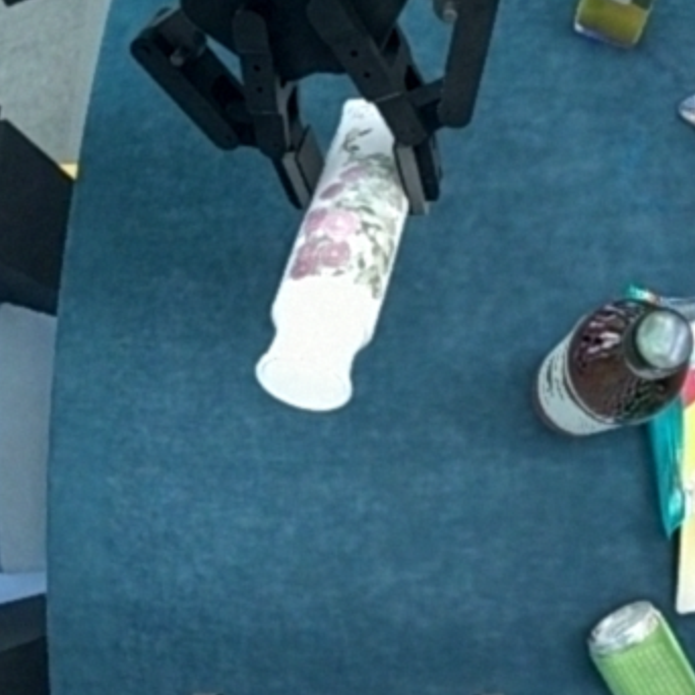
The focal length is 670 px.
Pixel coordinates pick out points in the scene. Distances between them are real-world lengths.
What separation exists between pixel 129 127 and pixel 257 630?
42.7cm

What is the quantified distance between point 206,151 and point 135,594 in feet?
1.18

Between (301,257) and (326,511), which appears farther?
(326,511)

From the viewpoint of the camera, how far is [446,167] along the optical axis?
0.50 meters

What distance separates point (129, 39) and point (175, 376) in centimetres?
32.9

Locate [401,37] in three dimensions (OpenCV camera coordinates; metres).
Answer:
(0.019, -0.112, 0.223)

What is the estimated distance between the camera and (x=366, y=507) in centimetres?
46.1

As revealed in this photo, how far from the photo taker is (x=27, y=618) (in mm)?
647

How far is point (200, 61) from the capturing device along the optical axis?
0.23 metres

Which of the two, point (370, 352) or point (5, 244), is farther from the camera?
point (5, 244)

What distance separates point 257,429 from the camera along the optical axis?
0.48m

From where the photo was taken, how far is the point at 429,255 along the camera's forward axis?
48.9 cm

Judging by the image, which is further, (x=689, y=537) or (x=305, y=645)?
(x=305, y=645)

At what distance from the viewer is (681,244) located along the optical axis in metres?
0.47

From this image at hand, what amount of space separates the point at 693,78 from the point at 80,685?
71.5cm

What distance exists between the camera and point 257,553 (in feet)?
1.52

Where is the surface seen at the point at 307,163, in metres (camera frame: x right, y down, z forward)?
(-0.016, -0.074, 0.261)
